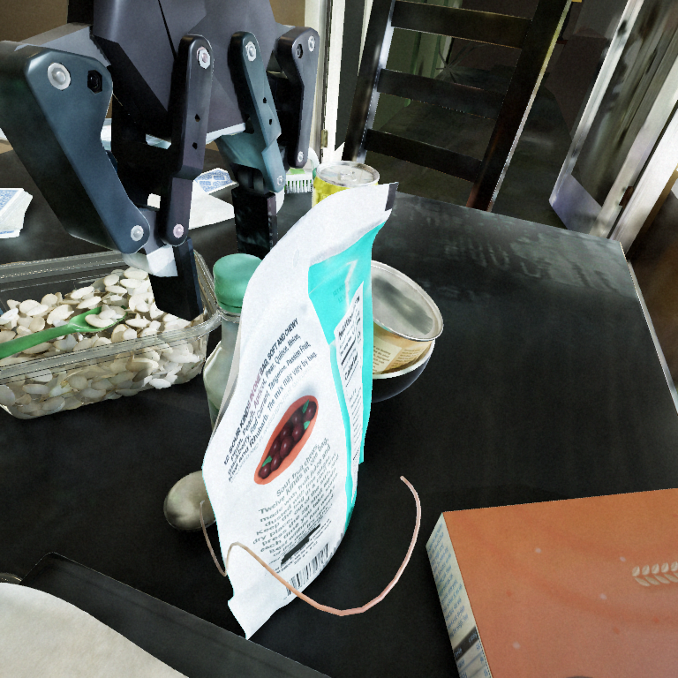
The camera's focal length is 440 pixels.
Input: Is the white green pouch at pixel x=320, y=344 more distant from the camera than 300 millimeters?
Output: No.
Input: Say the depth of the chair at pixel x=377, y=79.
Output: 1025 millimeters.
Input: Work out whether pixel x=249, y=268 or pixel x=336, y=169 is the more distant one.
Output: Pixel x=336, y=169.
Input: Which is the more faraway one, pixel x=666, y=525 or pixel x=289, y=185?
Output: Pixel x=289, y=185.
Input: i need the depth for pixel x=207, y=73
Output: 146 millimeters.
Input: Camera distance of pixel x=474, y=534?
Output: 245 millimeters.
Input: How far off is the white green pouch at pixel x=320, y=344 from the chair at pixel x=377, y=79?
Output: 1031 millimeters.
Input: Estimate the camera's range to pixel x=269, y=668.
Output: 196 millimeters.
